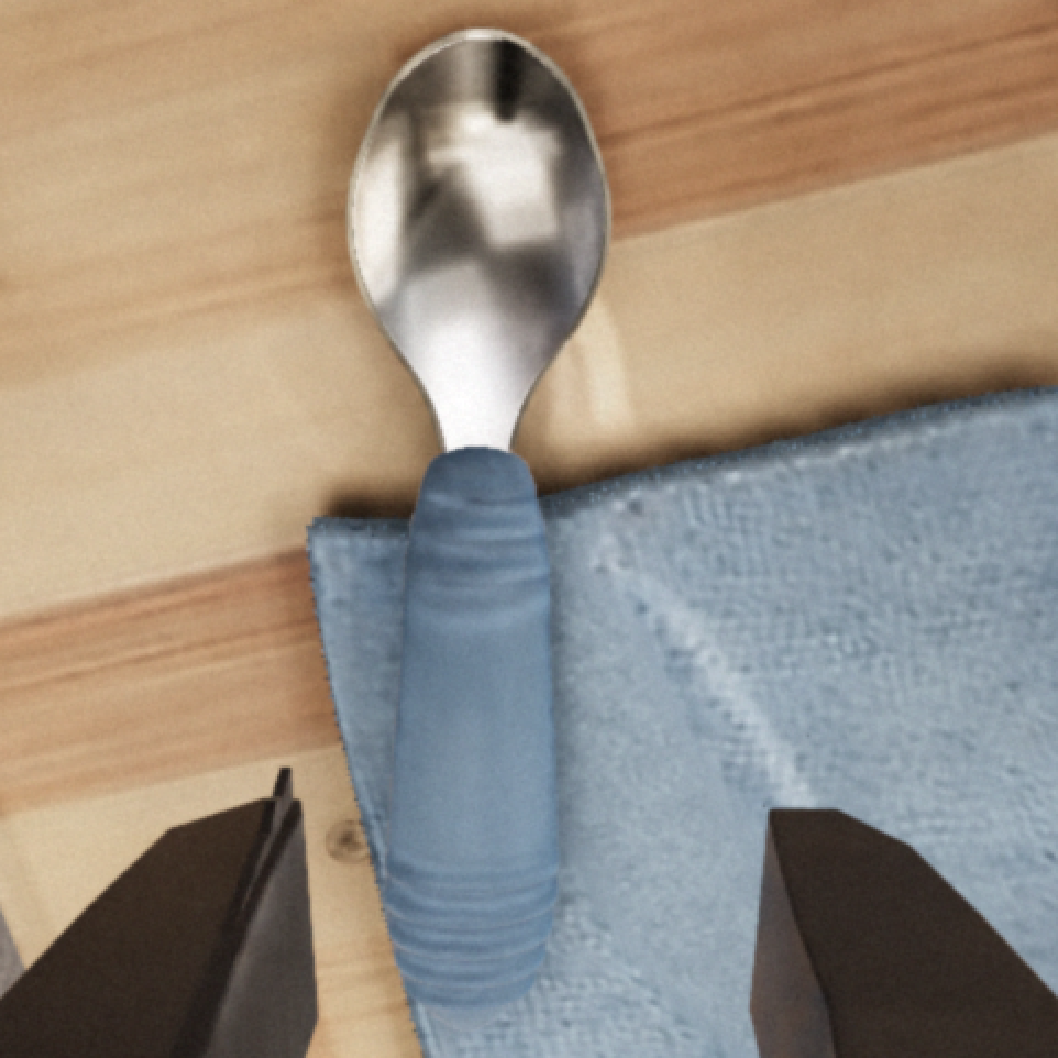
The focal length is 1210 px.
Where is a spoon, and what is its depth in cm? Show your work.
Position in the image: (518, 166)
Opposite edges: (478, 29), (478, 1028)
Span in pixels = 1028 - 29 = 999 px
Actual span ≈ 12.8 cm
Depth = focal length · actual span / span in pixels = 1210 · 12.8 / 999 = 15.5 cm
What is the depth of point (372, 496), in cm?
16.3
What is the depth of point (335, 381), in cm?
16.0
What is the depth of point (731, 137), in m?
0.15
